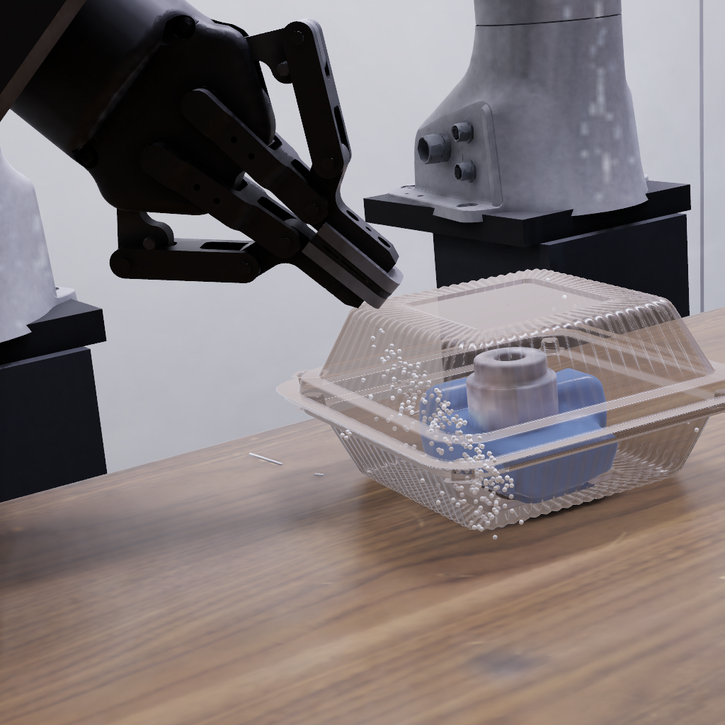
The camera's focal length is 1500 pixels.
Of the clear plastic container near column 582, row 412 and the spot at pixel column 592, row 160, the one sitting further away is the spot at pixel column 592, row 160.
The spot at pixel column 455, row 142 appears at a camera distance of 116.3 centimetres.
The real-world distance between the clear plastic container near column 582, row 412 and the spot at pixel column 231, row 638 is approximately 15.1 centimetres.
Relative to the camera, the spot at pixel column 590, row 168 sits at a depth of 110.5 centimetres.
